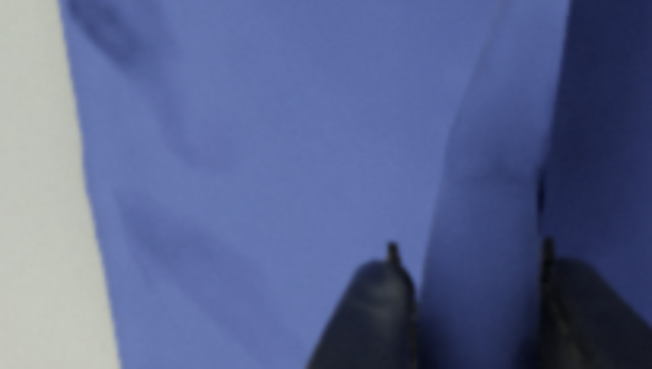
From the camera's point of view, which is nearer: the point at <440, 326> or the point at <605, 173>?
point at <440, 326>
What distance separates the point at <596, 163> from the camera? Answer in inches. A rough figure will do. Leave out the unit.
8
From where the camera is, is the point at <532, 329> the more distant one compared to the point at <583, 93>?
No.
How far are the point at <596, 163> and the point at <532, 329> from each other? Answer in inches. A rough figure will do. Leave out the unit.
5
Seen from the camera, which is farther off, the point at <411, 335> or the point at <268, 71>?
point at <268, 71>
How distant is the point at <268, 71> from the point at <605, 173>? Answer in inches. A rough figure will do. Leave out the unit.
3
